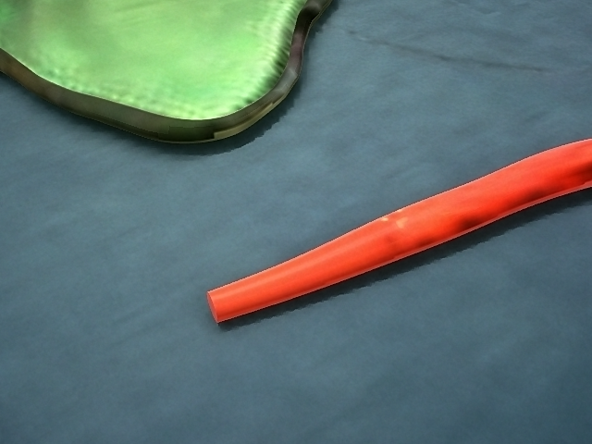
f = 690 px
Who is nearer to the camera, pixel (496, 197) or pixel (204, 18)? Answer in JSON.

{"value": "pixel (496, 197)"}

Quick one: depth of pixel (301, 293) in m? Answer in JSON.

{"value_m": 0.176}

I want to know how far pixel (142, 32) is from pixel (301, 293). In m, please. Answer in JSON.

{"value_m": 0.134}

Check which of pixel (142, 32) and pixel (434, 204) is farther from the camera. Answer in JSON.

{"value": "pixel (142, 32)"}

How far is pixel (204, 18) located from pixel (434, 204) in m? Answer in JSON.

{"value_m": 0.128}

